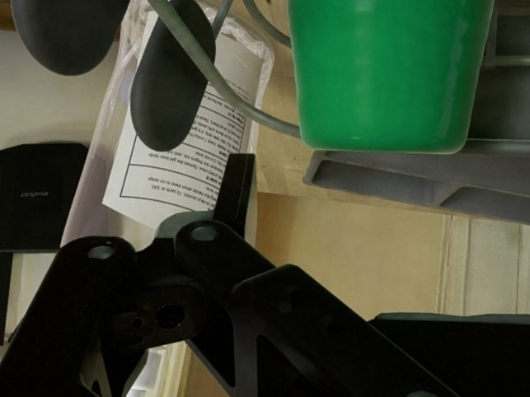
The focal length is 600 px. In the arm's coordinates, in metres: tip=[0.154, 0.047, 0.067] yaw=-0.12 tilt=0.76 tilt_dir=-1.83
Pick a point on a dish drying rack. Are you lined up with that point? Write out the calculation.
Dish drying rack: at (63, 30)
Going straight down, the gripper lands at: (406, 80)
Offset right in the picture ≈ -0.096 m
Offset up in the picture ≈ 0.014 m
Picture right, in the arm's axes = (cos(yaw), sin(yaw)) = (cos(-0.12), sin(-0.12)) = (0.993, -0.120)
Picture up, in the arm's axes = (-sin(yaw), cos(yaw)) = (0.120, 0.993)
Move = offset right * picture right + offset up * picture up = -0.096 * (0.993, -0.120) + 0.014 * (0.120, 0.993) = (-0.094, 0.025) m
Goal = tip + move = (0.154, 0.047) + (-0.094, 0.025) = (0.060, 0.072) m
Length of the move = sqrt((-0.094)^2 + 0.025^2) = 0.097 m
Lined up (within 0.02 m)? 0.097 >= 0.02, so no
